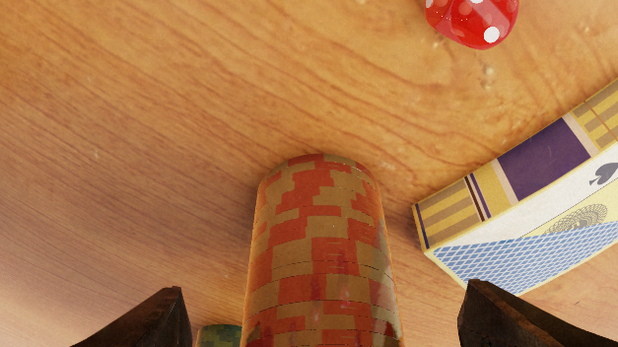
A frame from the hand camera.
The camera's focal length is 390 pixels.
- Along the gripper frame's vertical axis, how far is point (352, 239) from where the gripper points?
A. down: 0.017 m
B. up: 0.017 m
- B. up: 0.017 m
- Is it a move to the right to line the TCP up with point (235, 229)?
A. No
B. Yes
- A. No
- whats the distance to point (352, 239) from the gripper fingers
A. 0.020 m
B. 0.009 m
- A. 0.020 m
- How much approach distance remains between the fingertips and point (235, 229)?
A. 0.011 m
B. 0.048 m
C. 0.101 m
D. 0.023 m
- B. 0.048 m
